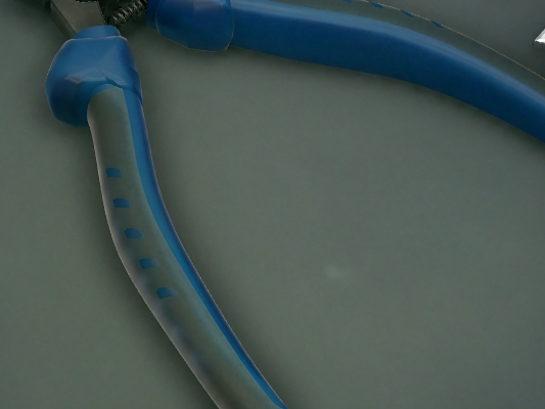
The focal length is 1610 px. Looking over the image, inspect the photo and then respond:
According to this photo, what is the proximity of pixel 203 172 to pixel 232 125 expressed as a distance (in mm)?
15

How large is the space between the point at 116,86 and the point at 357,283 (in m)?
0.073

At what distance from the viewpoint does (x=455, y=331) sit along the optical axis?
0.376 metres

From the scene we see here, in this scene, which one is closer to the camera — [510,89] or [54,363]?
[54,363]

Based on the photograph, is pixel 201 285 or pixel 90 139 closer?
pixel 201 285

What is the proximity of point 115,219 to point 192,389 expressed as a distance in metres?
0.042

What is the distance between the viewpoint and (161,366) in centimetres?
36.6

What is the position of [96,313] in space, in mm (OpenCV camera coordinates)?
(-41, 25, 371)

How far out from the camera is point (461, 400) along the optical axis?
0.368m

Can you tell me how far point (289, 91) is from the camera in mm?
401

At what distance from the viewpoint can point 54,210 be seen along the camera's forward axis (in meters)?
0.382

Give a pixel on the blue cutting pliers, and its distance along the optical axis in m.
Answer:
(107, 84), 0.374 m

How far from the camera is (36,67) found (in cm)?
39.9

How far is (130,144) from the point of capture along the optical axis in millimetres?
368

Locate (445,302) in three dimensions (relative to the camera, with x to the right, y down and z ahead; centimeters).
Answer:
(4.1, 2.3, 37.9)

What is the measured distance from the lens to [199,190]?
38.7cm
